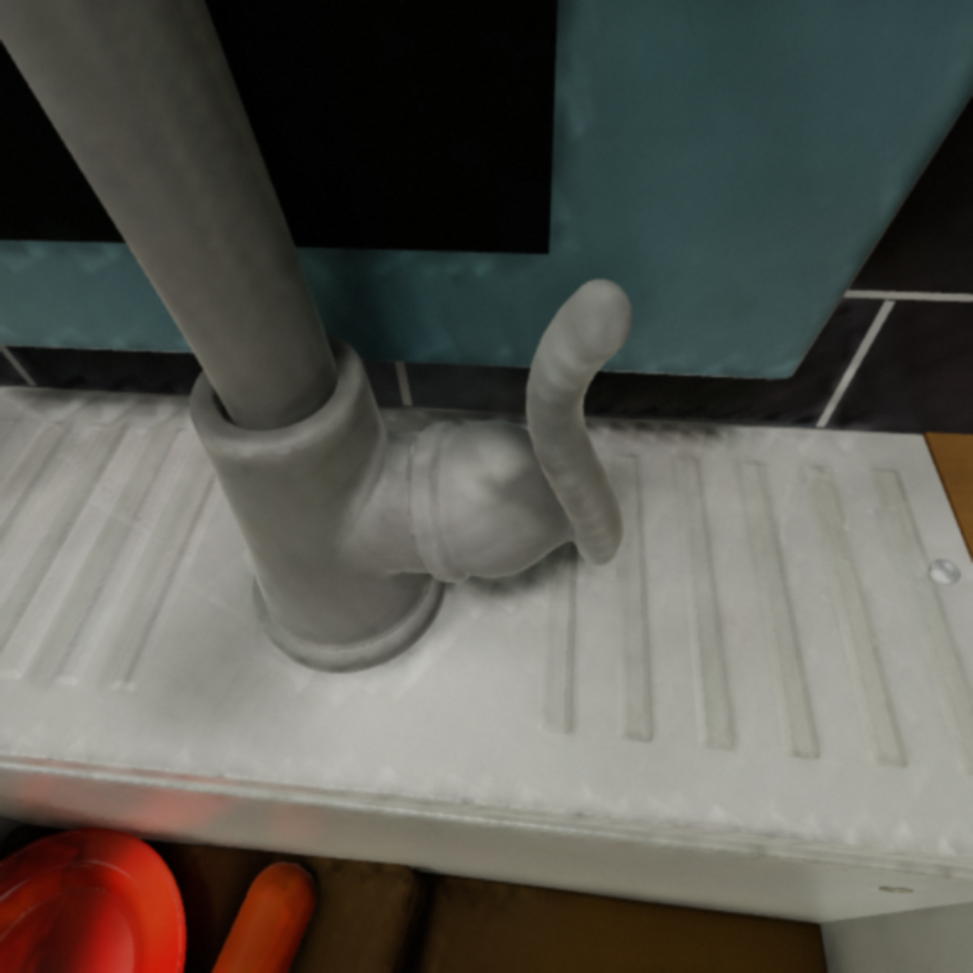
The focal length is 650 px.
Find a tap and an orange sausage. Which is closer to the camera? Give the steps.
Tap: pixel (490, 522), depth ≈ 11.8 cm
Orange sausage: pixel (245, 950), depth ≈ 21.9 cm
Compare the depths: 11.8 < 21.9
Closer: tap
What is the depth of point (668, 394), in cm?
19.3
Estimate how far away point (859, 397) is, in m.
0.186
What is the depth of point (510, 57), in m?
0.090
